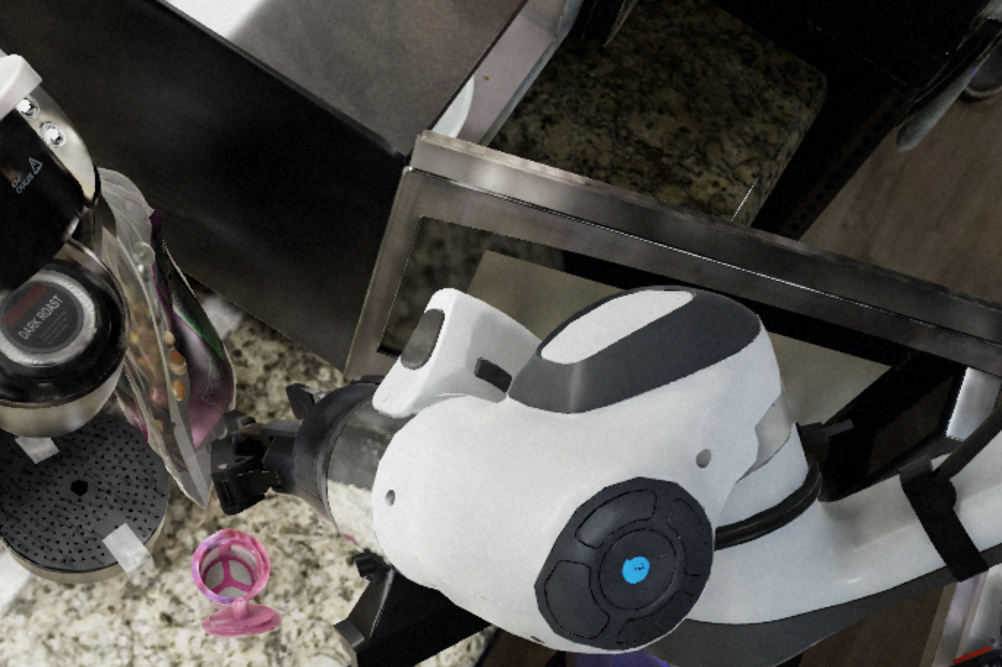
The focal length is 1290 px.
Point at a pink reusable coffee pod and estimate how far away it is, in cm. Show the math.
Pixel: (227, 575)
Edge pixels: (199, 589), (268, 576)
Apparent size = sqrt((268 - 199)^2 + (589 - 576)^2) = 70 px
Real size ≈ 4.5 cm
Depth = focal length * real size / apparent size = 1290 * 4.5 / 70 = 82.9 cm
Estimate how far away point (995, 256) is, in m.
2.234
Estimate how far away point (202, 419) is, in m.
0.856
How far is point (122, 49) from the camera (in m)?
0.743
